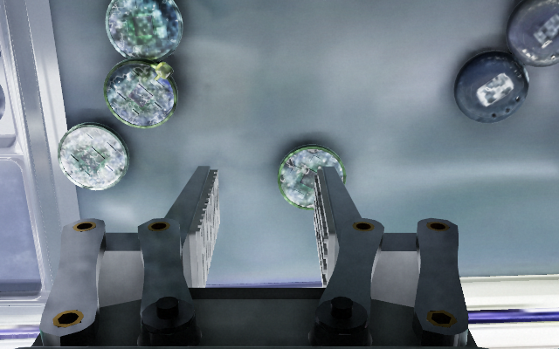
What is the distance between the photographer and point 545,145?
0.236 metres

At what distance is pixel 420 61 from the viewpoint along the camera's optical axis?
0.733 ft

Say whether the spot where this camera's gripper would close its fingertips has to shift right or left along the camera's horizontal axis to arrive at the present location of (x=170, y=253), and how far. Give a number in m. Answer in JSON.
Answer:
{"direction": "left", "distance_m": 0.022}

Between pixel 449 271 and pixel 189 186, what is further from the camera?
pixel 189 186

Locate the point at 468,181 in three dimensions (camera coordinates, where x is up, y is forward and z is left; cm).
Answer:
(-0.3, 24.1, -8.0)

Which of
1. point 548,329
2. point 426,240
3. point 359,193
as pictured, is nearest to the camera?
point 426,240

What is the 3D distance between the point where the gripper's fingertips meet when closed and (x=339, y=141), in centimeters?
4.2

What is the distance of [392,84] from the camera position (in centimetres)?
22.7

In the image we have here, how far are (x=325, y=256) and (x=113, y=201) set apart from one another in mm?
115

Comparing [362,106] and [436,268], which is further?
[362,106]

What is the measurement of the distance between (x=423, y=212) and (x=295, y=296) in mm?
130

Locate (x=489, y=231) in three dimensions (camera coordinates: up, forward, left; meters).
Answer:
(-0.025, 0.250, -0.092)

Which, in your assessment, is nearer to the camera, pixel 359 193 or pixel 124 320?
pixel 124 320

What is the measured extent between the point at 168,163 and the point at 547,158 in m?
0.159

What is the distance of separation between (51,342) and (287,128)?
14.1 cm

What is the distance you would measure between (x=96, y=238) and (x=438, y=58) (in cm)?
14.7

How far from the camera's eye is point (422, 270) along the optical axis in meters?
0.132

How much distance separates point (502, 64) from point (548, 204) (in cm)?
7.0

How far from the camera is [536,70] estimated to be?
0.225m

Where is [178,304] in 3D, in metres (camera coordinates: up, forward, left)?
(-0.027, 0.117, 0.021)

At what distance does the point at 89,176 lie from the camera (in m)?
0.234

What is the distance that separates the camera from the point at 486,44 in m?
0.221

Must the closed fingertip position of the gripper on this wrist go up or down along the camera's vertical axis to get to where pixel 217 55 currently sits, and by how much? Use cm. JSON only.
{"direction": "up", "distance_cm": 5.5}

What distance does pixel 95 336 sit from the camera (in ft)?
0.376

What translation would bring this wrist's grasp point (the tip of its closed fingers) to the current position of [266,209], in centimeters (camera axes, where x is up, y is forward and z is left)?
(-0.7, 3.0, 0.0)

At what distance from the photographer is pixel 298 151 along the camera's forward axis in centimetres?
23.1

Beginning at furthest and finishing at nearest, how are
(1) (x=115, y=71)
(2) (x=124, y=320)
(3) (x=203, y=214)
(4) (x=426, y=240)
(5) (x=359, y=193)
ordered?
(5) (x=359, y=193), (1) (x=115, y=71), (3) (x=203, y=214), (4) (x=426, y=240), (2) (x=124, y=320)
